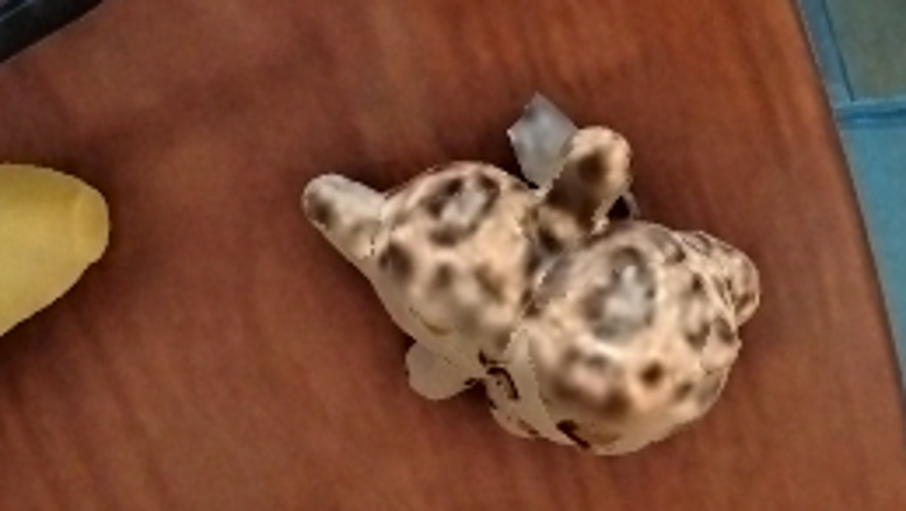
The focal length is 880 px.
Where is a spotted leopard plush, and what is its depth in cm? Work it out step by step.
Location: (638, 306)
Edges: (421, 171), (691, 426)
Apparent size = √((691 - 421)² + (426 - 171)²) = 371 px
Real size ≈ 5.2 cm
Distance from the camera = focal length · real size / apparent size = 880 · 5.2 / 371 = 12.3 cm
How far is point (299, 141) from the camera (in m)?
0.138
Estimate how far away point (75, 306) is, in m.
0.141
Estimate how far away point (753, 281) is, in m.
0.133
